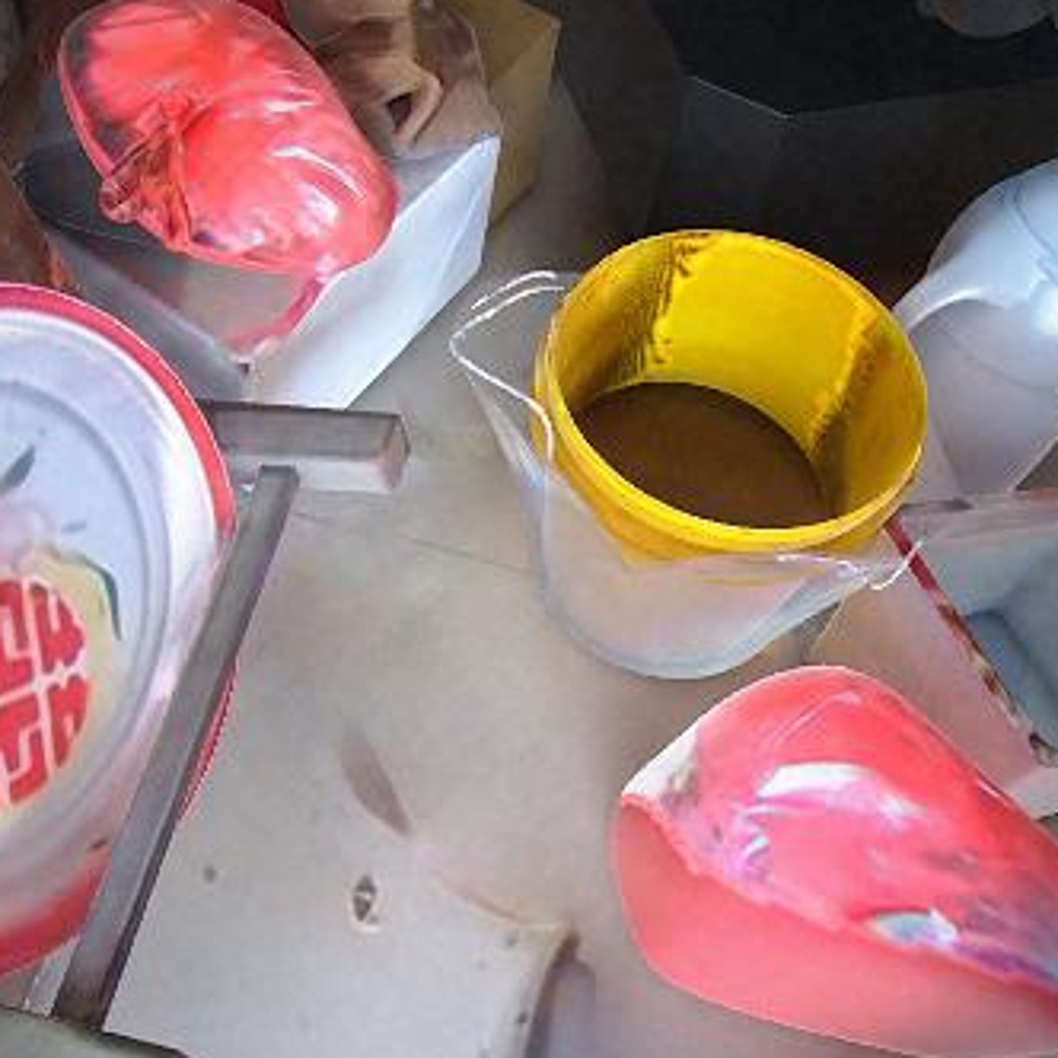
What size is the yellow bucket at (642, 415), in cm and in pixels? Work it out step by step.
True size ≈ 29.5 cm
Edges: (522, 507), (917, 359)
Size in pixels = sqrt((917 - 522)^2 + (507 - 359)^2) = 422 px
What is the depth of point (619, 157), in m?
1.279
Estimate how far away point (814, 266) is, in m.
0.967
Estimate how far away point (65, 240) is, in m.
1.013
